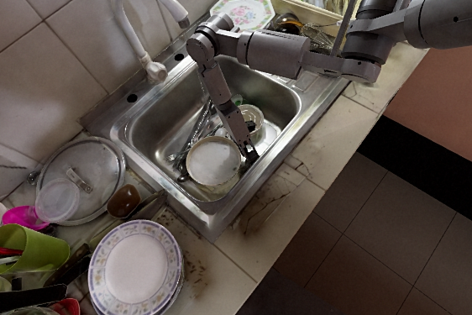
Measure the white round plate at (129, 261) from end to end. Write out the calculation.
Actual size ≈ 19.2 cm
Opposite edges: (102, 239), (166, 303)
Size in the image = sqrt((166 - 102)^2 + (303 - 239)^2) = 91 px
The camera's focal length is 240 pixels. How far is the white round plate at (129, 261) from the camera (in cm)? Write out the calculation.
Distance = focal length * actual size / size in the image = 240 * 19.2 / 91 = 50.6 cm
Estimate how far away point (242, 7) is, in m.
0.760
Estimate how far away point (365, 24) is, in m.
0.361
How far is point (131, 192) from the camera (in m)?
0.563
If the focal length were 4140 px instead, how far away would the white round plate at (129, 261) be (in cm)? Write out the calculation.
Distance = focal length * actual size / size in the image = 4140 * 19.2 / 91 = 873.5 cm
